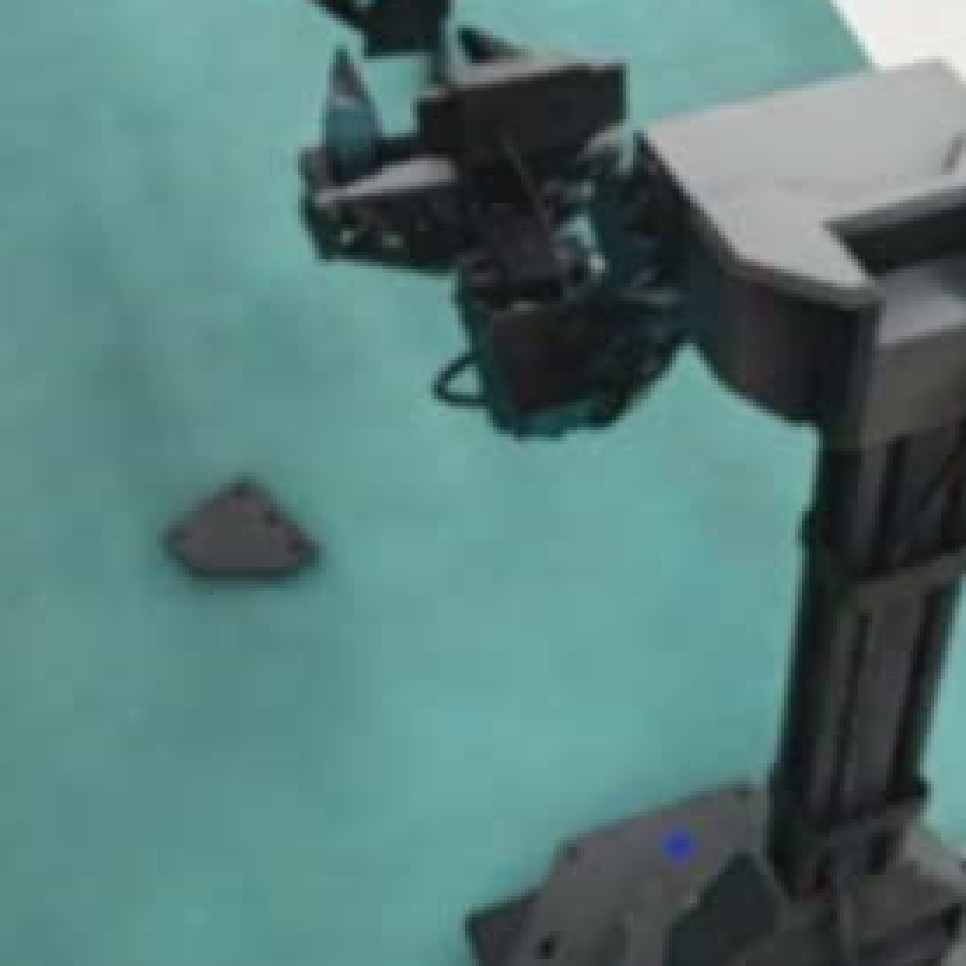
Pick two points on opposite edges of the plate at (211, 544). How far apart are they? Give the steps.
Actual size ≈ 5.1 cm
Edges: (206, 577), (279, 504)
Size in pixels = √((279 - 206)² + (577 - 504)²) = 103 px
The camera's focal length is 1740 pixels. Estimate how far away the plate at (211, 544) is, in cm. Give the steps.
Depth = focal length · actual size / size in pixels = 1740 · 5.1 / 103 = 86.2 cm
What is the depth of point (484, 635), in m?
0.83
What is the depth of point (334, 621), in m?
0.83
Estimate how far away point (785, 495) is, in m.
0.89
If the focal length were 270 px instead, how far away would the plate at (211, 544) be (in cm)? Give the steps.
Depth = focal length · actual size / size in pixels = 270 · 5.1 / 103 = 13.4 cm
